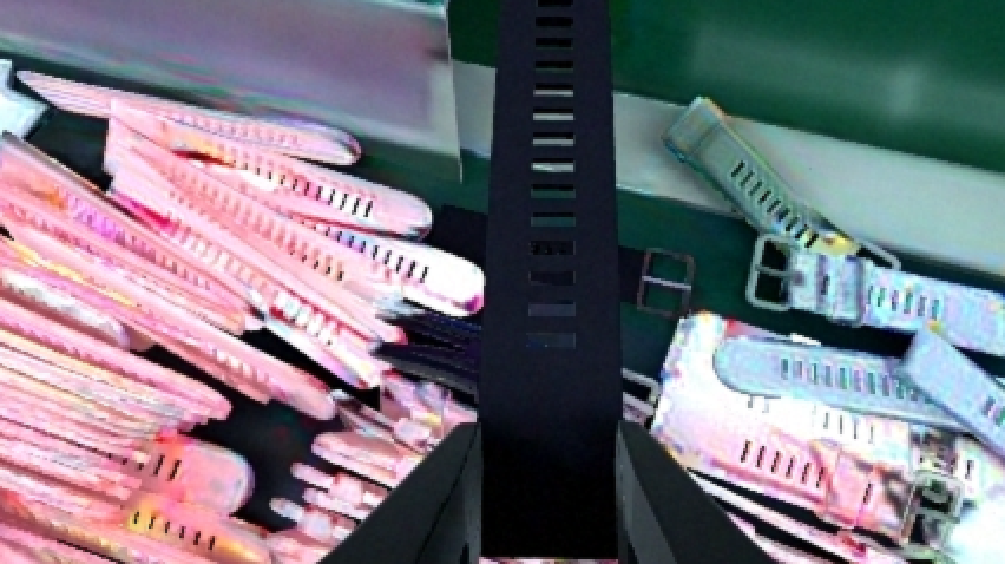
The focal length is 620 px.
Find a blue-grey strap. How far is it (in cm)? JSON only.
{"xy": [732, 362], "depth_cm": 20.3}
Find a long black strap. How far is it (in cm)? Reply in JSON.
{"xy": [531, 496], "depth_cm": 8.5}
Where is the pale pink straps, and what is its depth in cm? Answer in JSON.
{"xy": [697, 407], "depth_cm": 19.4}
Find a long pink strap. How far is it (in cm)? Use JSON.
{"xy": [138, 197], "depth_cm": 21.3}
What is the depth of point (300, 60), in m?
0.199
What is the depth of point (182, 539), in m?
0.183
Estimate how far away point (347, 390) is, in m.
0.208
